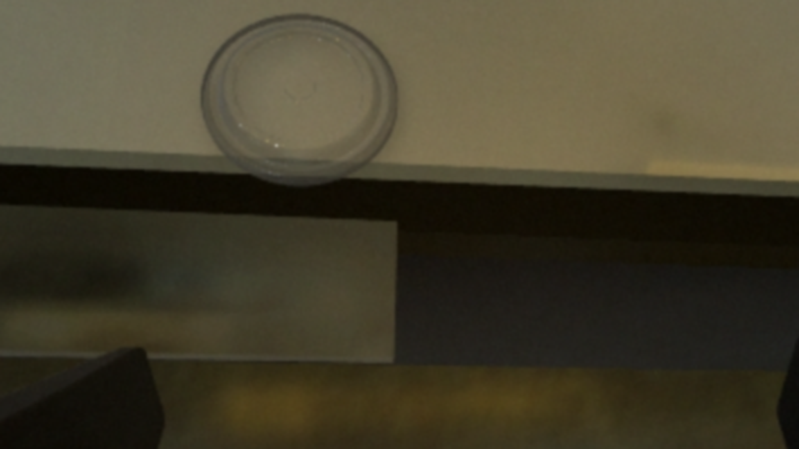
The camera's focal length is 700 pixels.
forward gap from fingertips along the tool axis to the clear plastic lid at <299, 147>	9.1 in
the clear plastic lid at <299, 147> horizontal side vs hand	Left
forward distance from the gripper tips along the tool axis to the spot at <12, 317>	10.3 in
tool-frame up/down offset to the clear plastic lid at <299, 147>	2.0 in down
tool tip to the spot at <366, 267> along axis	12.2 in
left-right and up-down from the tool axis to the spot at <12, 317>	10.6 in left, 6.6 in down
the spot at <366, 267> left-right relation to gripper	Left
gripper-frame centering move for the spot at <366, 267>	2.6 in left, 6.4 in down
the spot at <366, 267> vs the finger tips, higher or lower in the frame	Higher
